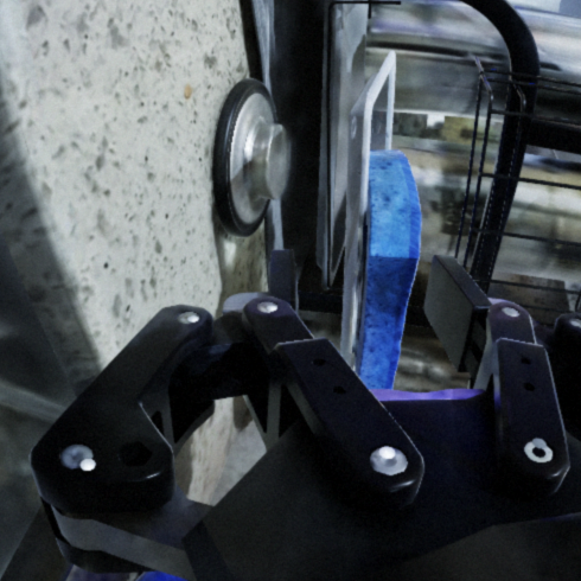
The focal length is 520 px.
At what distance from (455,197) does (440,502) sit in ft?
0.90

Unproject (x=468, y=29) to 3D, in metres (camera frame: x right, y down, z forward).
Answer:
(0.101, -0.144, 0.251)

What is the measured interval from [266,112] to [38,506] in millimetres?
219

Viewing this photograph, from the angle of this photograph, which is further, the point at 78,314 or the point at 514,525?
the point at 78,314

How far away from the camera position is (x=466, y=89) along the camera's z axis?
26.6 cm

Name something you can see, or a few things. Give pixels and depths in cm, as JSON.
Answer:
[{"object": "sink drain stopper", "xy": [241, 154], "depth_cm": 24.1}]

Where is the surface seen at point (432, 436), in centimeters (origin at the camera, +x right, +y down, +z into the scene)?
(2.5, 2.6, 8.7)

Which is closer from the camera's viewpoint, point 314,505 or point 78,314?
point 314,505

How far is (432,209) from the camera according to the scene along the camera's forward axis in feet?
1.05

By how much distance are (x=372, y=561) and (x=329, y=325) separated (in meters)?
0.34

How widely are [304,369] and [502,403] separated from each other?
37 mm

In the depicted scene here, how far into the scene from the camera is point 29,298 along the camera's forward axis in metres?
0.15

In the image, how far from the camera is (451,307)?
0.15 m

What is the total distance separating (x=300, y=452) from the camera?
0.08m

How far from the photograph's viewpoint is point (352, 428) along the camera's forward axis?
0.259 feet

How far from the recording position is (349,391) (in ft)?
0.29

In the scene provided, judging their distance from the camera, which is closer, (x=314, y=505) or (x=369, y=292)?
(x=314, y=505)

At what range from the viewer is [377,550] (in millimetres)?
65
